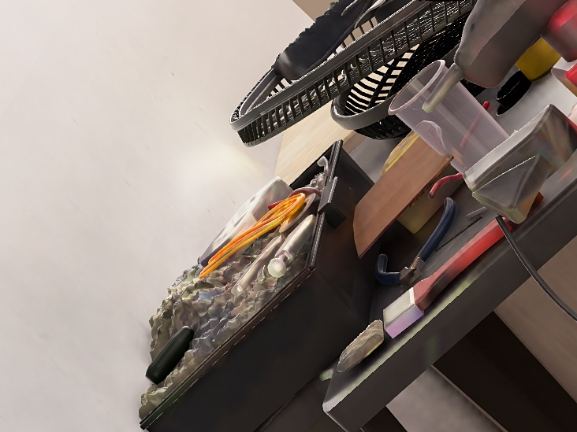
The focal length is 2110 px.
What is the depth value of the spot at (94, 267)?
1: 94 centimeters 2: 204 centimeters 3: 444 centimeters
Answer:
2
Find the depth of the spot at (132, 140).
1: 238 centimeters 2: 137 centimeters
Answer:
1
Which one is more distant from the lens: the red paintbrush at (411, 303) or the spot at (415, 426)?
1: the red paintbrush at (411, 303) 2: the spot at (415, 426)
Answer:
2
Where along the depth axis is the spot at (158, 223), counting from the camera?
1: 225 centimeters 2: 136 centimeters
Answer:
1
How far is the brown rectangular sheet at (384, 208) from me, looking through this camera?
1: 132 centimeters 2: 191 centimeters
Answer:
2
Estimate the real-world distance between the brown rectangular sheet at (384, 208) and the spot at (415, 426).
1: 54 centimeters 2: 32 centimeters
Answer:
1
